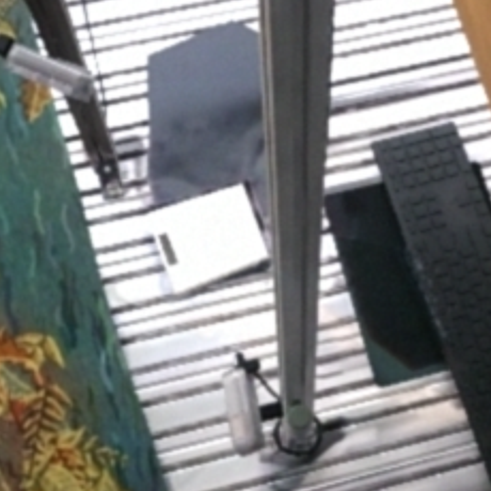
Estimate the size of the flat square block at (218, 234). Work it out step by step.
True size ≈ 12.2 cm
Opposite edges: (160, 255), (256, 222)
Size in pixels = √((256 - 160)² + (255 - 222)²) = 102 px
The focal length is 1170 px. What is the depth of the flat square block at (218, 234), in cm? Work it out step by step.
Depth = focal length · true size / size in pixels = 1170 · 12.2 / 102 = 139.9 cm
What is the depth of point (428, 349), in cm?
139.7
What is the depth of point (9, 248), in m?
1.42
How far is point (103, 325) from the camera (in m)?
1.39
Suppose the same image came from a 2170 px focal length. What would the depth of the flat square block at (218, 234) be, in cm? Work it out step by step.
Depth = focal length · true size / size in pixels = 2170 · 12.2 / 102 = 259.5 cm
